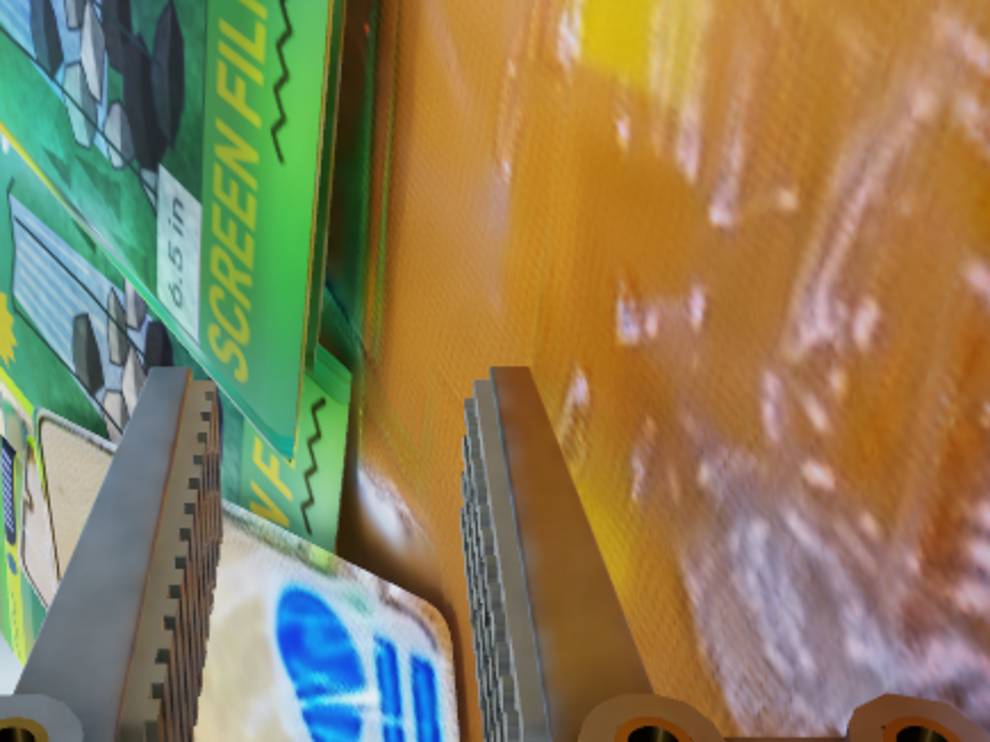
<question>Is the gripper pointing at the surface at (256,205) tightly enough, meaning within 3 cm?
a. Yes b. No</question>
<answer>a</answer>
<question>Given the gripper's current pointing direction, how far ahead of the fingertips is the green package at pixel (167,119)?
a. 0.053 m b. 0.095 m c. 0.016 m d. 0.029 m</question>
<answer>b</answer>
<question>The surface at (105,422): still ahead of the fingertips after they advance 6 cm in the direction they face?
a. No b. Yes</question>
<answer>b</answer>
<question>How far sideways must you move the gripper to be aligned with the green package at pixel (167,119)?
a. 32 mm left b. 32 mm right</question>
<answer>a</answer>
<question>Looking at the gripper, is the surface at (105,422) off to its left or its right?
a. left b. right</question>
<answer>a</answer>
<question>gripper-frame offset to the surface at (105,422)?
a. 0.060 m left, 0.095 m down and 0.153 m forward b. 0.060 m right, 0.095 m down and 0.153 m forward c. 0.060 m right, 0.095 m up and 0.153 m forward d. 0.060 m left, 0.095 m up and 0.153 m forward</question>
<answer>a</answer>
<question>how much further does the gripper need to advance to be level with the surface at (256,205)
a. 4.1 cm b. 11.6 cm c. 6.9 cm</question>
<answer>c</answer>
